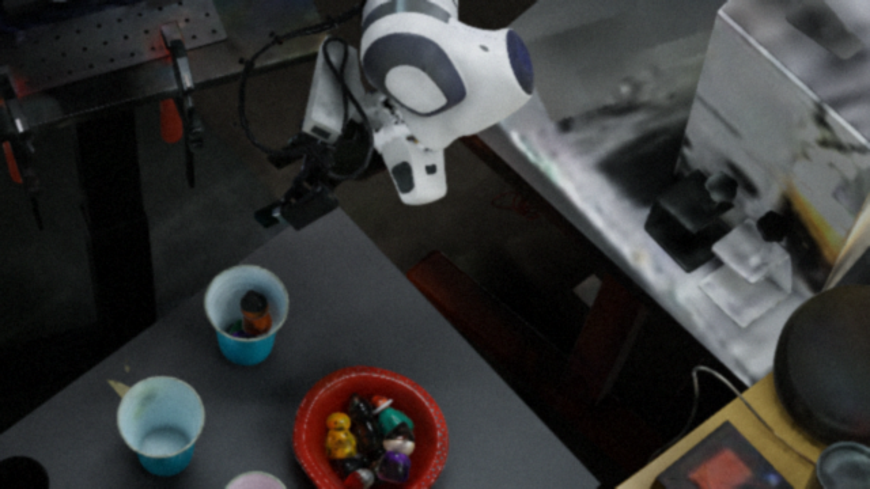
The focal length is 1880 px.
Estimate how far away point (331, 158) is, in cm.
198.8
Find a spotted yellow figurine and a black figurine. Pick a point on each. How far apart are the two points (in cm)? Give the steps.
Spotted yellow figurine: pixel (337, 443), depth ≈ 218.9 cm
Black figurine: pixel (363, 427), depth ≈ 219.8 cm
Gap across the image ≈ 3.5 cm
Depth gap = 219.8 − 218.9 = 0.9 cm
Total distance = √(gap across the image² + depth gap²) = √(3.5² + 0.9²) = 3.6 cm
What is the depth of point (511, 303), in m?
3.134
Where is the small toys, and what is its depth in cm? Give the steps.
Position in the image: (404, 440)
Edges: (391, 481), (403, 421)
Apparent size = √((403 − 391)² + (481 − 421)²) = 61 px
Real size ≈ 7.1 cm
Depth = focal length × real size / apparent size = 1880 × 7.1 / 61 = 218.8 cm
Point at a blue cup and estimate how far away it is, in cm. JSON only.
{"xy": [226, 296], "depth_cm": 221.6}
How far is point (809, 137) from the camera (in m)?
2.191
